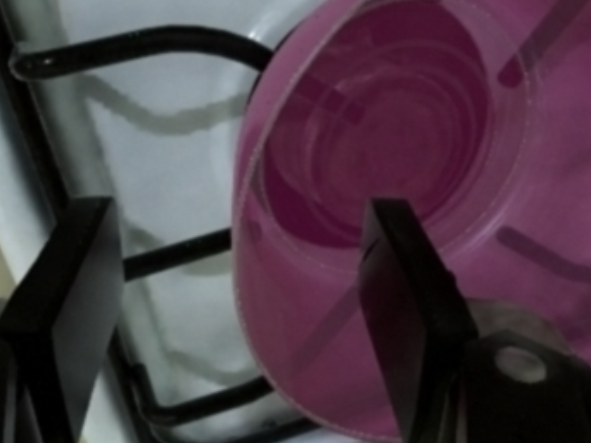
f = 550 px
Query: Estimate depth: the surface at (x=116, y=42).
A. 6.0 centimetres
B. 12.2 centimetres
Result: B.
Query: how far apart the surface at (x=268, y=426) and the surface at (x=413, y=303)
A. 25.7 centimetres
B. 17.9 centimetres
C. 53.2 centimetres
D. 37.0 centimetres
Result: B.
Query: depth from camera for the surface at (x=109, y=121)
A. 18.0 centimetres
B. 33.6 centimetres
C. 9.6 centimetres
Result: A.
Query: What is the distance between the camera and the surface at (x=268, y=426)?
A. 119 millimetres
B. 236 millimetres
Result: B.
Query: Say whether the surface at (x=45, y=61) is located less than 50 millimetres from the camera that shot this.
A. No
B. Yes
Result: A.
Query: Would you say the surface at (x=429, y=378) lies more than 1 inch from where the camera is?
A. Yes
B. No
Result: A.
